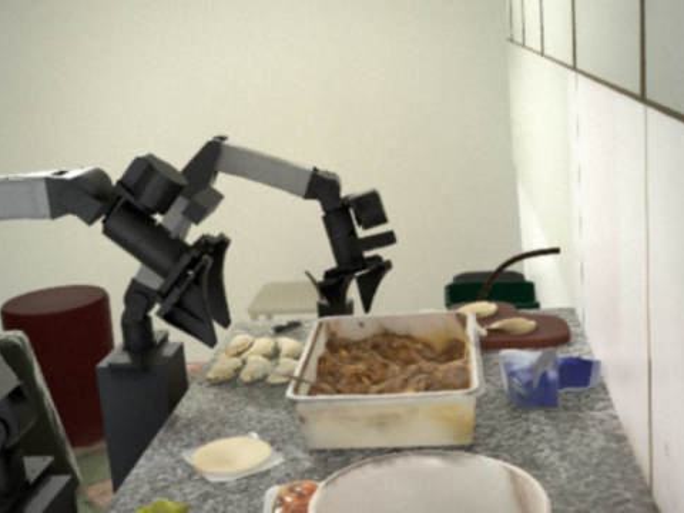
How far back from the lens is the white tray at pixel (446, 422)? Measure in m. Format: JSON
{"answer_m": 1.40}

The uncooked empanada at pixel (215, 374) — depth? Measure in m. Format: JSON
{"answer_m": 1.76}

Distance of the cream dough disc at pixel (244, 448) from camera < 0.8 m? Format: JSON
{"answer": false}

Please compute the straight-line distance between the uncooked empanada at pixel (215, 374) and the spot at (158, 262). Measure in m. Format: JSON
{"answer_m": 0.57}

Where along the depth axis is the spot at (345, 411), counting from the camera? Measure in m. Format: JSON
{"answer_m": 1.41}

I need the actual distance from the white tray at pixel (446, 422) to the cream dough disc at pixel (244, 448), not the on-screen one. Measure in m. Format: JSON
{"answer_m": 0.31}

